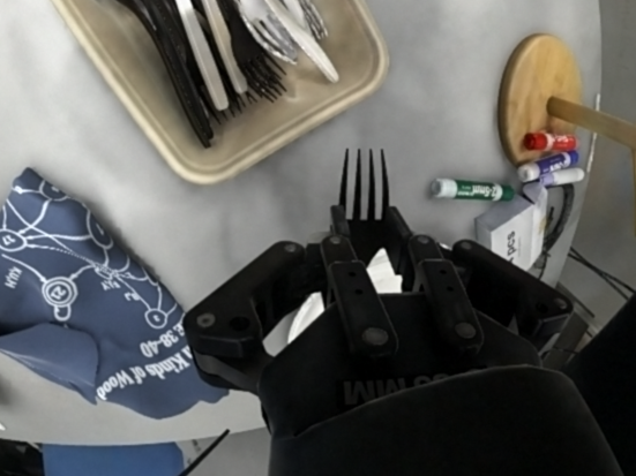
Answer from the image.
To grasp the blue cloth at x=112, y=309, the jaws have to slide left.
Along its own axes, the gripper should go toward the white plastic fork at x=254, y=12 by 0.066 meters to the left and 0.122 meters up.
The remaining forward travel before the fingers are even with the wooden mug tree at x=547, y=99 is 0.137 meters.
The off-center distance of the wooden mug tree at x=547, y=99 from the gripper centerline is 0.236 meters to the right.
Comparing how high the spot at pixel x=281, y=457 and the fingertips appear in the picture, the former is lower.
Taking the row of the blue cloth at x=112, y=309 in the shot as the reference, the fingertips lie above it.
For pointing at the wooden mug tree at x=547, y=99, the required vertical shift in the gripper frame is up.
